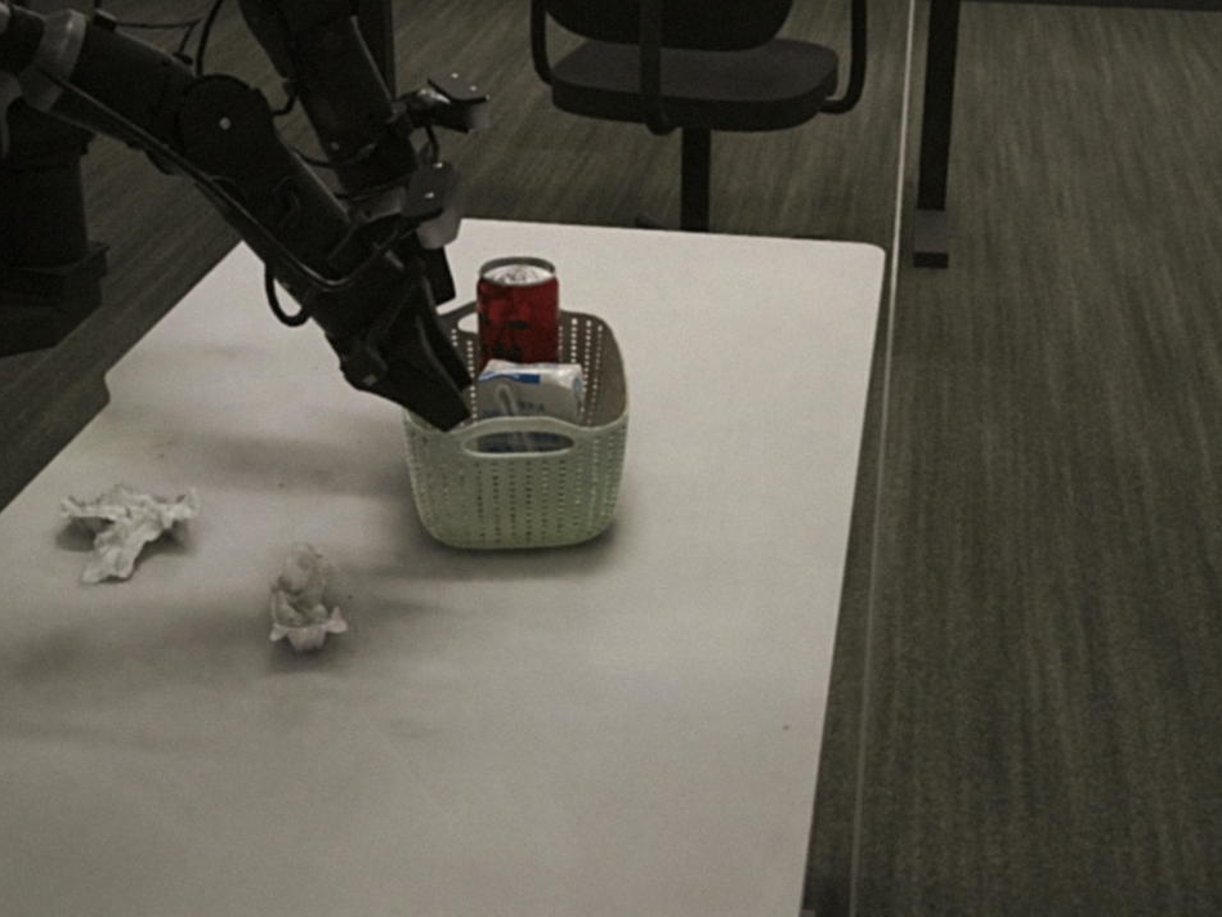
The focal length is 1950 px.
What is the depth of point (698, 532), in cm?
131.4
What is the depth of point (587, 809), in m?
1.030
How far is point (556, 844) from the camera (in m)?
1.003
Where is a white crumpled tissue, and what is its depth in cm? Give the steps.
Position in the image: (122, 550)
Opposite edges: (86, 564), (198, 494)
Span in pixels = √((198 − 86)² + (564 − 494)²) = 132 px
Physical span ≈ 8.2 cm
Depth = focal length × physical span / span in pixels = 1950 × 8.2 / 132 = 121.1 cm
